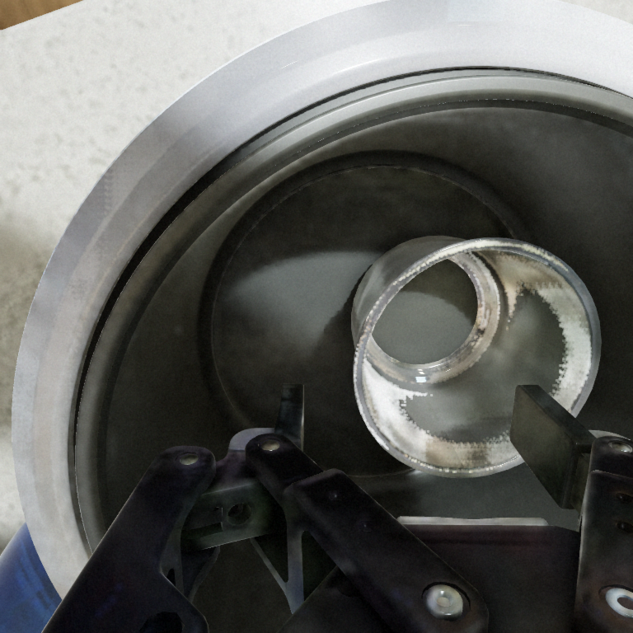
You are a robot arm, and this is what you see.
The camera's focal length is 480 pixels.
Operator: Is pixel (x=414, y=502) still farther away than 40 millimeters along the line the tool tip is pointing?
Robot: Yep.
Operator: In the left-right direction, how far is the small metal bowl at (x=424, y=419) from the fingers? I need it in millimetres.
Robot: Just about 24 millimeters right.
Operator: Which way is pixel (x=414, y=502) from the fingertips, left or right, and how far? I need it in millimetres.
Robot: 27 millimeters right, more or less.
Operator: depth of the small metal bowl
I need it in millimetres.
Robot: It's roughly 247 millimeters from the lens.
Operator: Is the gripper's aim off pixel (x=339, y=218) by no more than 20 millimeters?
Robot: Nope.
Operator: How much do the fingers need to go left or right to get in line with pixel (x=543, y=166)? I need it in millimetres.
Robot: Estimate: 56 millimeters right.
Operator: Along the line the hand is pointing, how far ahead of the fingertips does pixel (x=543, y=166) lie? I need it in millimetres.
Robot: Close to 37 millimeters.
Operator: Estimate how far from the lens pixel (x=339, y=218) is. I need it in millimetres.
Robot: Roughly 253 millimeters.
